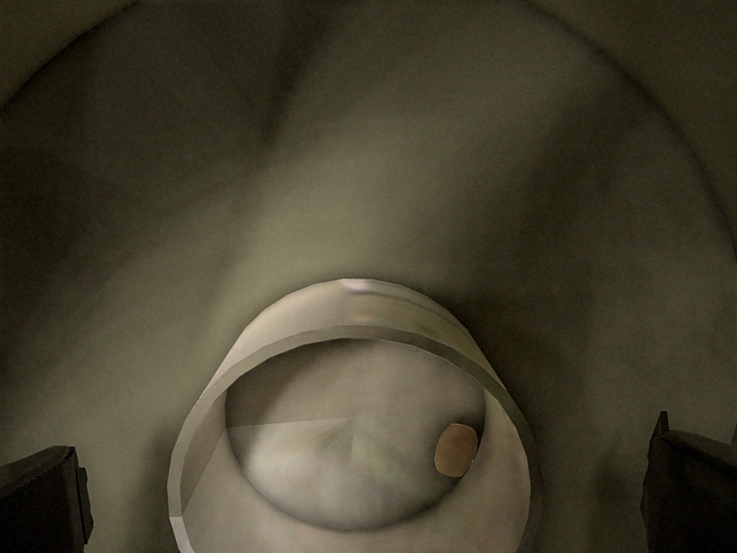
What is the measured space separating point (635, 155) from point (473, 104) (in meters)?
0.024

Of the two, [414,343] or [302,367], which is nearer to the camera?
[414,343]

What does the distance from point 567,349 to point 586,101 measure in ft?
0.118

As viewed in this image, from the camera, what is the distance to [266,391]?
104 millimetres

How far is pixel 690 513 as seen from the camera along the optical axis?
0.073 metres

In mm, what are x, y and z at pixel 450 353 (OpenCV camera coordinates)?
(9, 9, 79)

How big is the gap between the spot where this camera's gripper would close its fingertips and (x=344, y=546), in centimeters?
2.8

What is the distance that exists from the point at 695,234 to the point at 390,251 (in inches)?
1.73

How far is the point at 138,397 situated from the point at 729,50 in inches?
3.52

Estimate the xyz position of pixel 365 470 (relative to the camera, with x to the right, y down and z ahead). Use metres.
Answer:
(0.000, 0.030, 0.108)

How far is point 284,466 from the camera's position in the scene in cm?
10.7

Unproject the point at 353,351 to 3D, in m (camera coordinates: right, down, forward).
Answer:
(-0.002, 0.011, 0.102)

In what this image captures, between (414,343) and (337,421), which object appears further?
(337,421)

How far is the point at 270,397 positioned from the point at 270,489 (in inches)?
0.61

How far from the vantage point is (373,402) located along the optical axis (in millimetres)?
105

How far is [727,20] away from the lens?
2.67 inches

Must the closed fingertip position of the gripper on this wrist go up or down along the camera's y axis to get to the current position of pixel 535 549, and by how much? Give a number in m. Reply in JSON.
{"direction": "down", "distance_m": 0.020}

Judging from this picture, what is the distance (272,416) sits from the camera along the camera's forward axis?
10.5cm

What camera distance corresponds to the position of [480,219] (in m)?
0.099

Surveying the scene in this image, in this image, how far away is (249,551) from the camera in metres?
0.097

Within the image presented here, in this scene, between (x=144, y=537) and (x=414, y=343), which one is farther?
(x=144, y=537)

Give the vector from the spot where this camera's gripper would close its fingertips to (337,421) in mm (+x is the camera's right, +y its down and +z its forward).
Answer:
(-5, -3, 21)

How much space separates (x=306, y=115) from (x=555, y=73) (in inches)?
1.34

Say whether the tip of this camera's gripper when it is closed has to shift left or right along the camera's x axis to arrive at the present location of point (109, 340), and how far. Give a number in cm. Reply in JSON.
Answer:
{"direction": "left", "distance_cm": 3.8}

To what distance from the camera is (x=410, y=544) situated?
0.105 m
